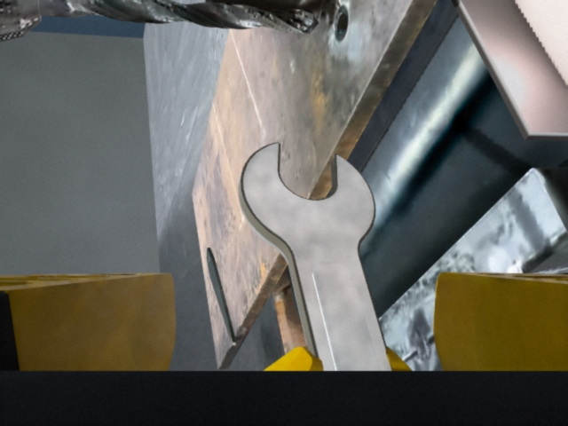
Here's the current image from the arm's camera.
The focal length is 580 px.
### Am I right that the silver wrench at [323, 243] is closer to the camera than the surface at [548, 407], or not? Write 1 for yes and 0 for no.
0

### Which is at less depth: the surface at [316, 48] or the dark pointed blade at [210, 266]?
The surface at [316, 48].

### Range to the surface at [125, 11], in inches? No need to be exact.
About 11 inches.

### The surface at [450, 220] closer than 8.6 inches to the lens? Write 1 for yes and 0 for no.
0

